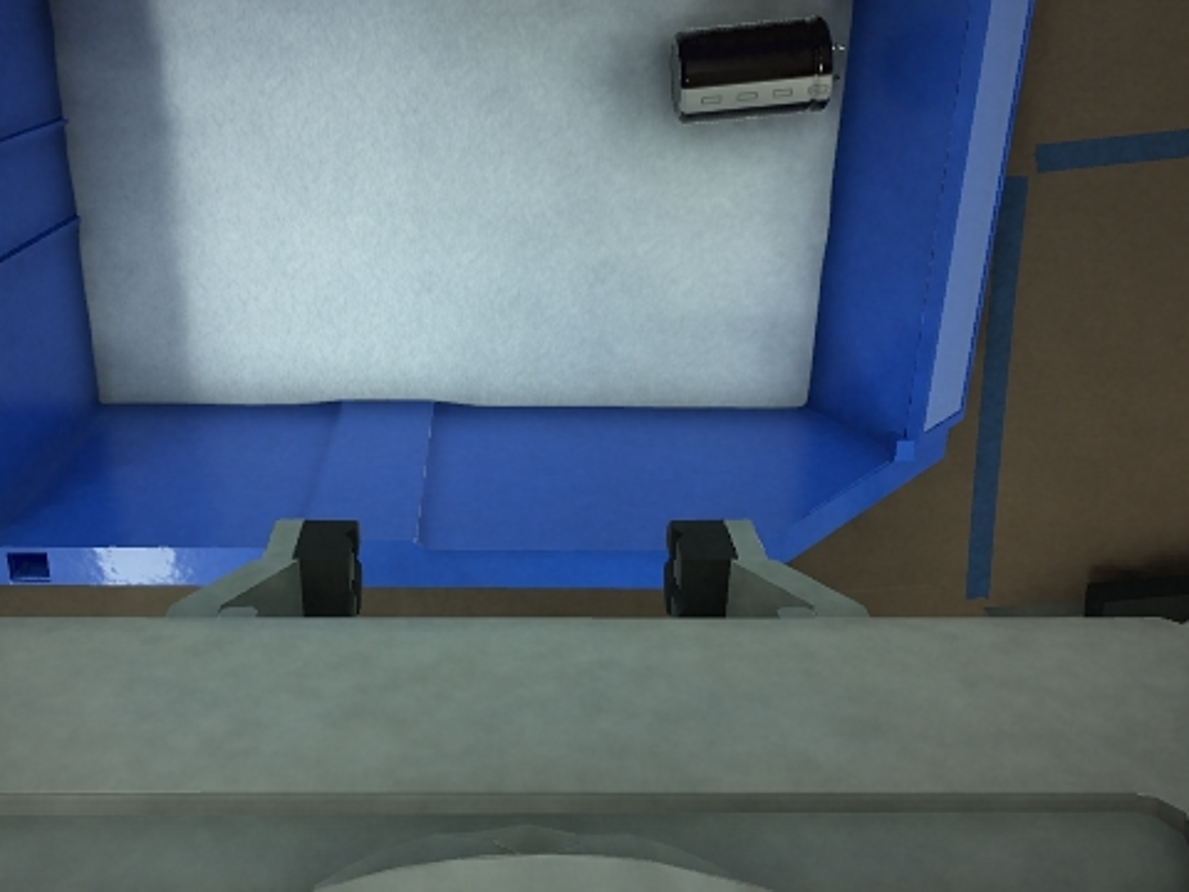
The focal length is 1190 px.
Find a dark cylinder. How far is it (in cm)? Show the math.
Position in the image: (702, 73)
Edge pixels: (671, 78), (832, 62)
Size in the image = sqrt((832 - 671)^2 + (78 - 62)^2) = 162 px
Real size ≈ 4.9 cm
Distance = focal length * real size / size in the image = 1190 * 4.9 / 162 = 36.0 cm
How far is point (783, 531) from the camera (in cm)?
35.1
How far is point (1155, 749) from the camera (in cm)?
13.9
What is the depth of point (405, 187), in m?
0.405
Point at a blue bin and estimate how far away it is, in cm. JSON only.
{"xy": [546, 476], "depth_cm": 38.4}
